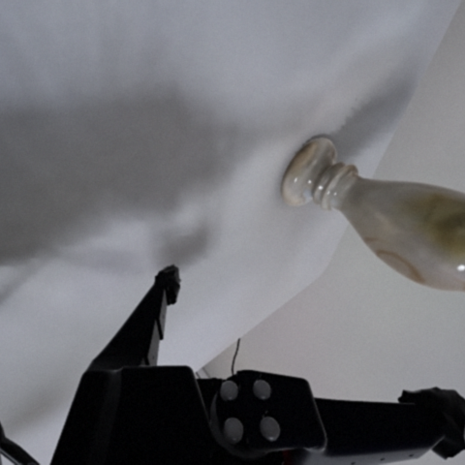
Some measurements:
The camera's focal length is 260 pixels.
From the hand's current position, the marble vase is to the right.
To grasp the point at <72, 41>, the jaws have to slide left.
For alignment with the point at <384, 70>, the direction of travel is right.
